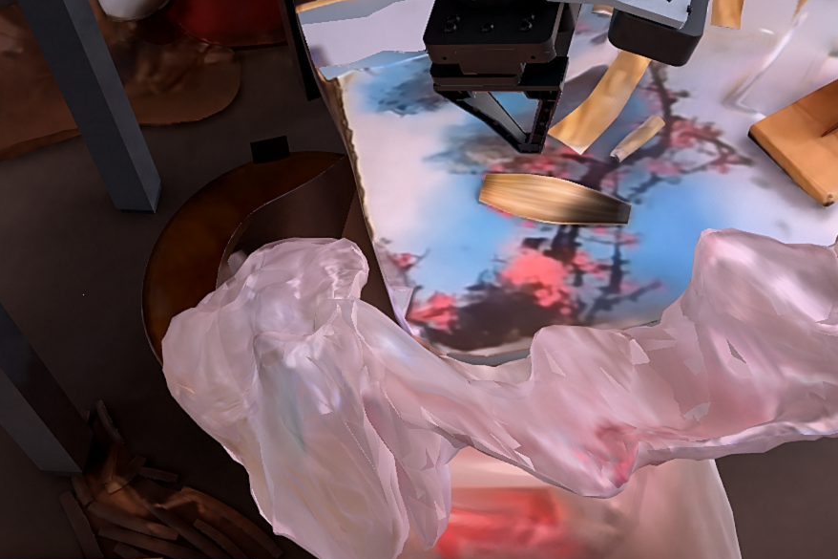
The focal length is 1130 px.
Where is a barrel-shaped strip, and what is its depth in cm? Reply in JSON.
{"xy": [524, 195], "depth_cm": 69.6}
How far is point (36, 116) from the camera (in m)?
1.32
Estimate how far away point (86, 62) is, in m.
1.07
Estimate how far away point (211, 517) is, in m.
1.09
